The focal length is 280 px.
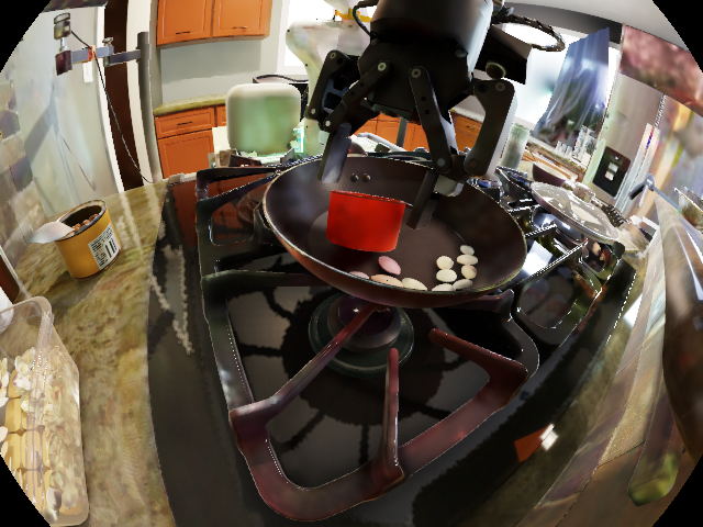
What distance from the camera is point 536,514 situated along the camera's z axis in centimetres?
9.7

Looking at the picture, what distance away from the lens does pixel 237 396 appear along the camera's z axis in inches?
5.42

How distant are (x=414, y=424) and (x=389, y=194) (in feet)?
0.710

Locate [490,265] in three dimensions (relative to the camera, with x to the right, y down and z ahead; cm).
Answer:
(10.7, 0.1, 19.4)

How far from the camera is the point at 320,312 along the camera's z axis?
226mm

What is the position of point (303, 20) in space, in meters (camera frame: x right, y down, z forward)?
(-0.116, -0.590, 0.477)

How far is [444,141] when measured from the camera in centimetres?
13.7

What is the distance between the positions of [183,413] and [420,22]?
0.282m

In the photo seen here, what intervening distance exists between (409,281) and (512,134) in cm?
70.0

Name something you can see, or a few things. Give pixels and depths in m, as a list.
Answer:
- stove grate [366, 485]: 0.106 m
- red measuring cup [345, 214]: 0.169 m
- yellow can [89, 244]: 0.204 m
- glass pot lid [590, 217]: 0.313 m

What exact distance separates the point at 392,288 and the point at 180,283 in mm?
219

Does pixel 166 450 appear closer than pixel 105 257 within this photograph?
Yes

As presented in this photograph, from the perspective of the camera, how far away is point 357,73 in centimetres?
17.5

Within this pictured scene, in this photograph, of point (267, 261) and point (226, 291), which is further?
point (267, 261)

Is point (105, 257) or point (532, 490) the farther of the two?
point (105, 257)

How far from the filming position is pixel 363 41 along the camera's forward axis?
0.522 m

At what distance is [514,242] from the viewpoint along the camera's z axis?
18.7 cm

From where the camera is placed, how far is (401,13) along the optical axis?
0.353 ft
